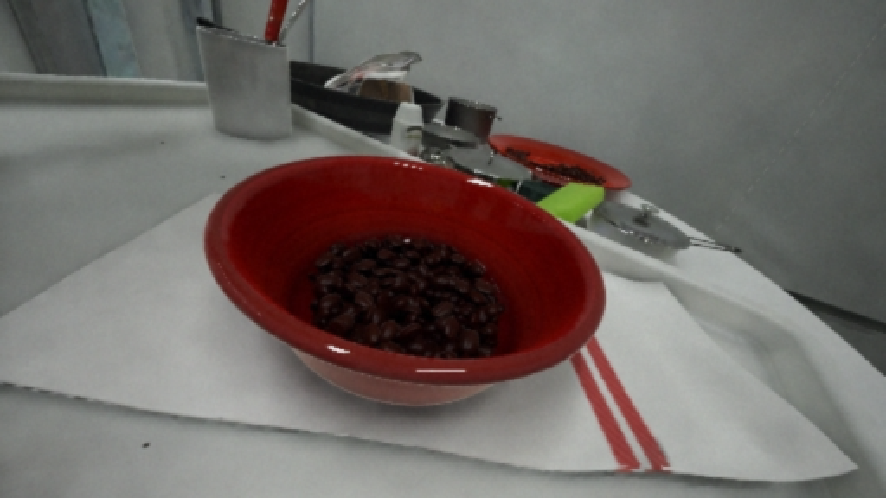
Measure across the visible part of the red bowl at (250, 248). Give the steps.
Real span ≈ 12.9 cm
Edge pixels: (204, 232), (596, 330)
Apparent span = sqrt((596 - 204)^2 + (330 - 232)^2) = 404 px
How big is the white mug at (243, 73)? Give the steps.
Real span ≈ 12.3 cm
Edge pixels: (242, 34), (246, 138)
Apparent span = sqrt((246 - 242)^2 + (138 - 34)^2) = 104 px
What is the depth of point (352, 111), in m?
0.43
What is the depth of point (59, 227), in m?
0.17
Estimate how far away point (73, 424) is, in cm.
9.7
